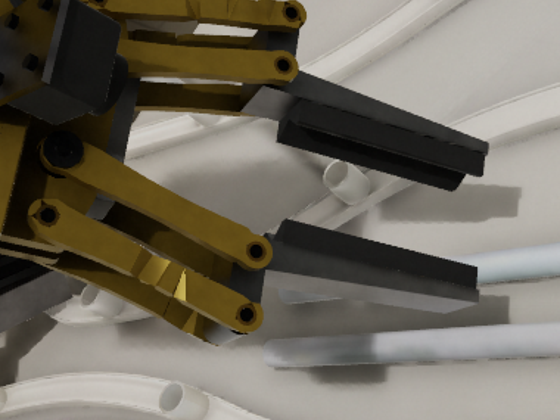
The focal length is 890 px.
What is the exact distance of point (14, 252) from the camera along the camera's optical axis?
24.8cm

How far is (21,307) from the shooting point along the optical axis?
0.464 metres

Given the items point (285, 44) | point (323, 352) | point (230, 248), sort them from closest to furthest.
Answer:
point (230, 248)
point (285, 44)
point (323, 352)

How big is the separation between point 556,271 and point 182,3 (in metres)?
0.156

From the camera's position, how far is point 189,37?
11.46 inches

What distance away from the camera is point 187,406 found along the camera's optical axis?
1.224 feet

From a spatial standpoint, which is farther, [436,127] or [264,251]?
[436,127]

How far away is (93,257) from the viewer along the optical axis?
0.769 ft

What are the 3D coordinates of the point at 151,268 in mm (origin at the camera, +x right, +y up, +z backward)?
(-35, -16, -240)

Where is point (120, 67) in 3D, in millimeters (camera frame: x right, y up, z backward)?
(-40, 36, -224)

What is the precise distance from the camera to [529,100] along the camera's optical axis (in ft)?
1.144

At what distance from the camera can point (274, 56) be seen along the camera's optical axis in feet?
0.882

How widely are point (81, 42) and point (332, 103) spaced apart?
91 millimetres

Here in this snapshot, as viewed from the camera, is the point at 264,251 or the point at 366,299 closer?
the point at 264,251

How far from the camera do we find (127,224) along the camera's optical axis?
0.877 feet

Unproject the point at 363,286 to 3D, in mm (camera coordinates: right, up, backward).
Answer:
(25, -23, -267)

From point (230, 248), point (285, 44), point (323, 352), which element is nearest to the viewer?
point (230, 248)

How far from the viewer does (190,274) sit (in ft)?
0.793

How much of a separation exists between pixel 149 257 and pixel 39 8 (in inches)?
2.77

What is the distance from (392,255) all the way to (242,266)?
0.165 feet

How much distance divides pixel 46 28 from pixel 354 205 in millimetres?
198

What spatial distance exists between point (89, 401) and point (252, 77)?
0.229 m
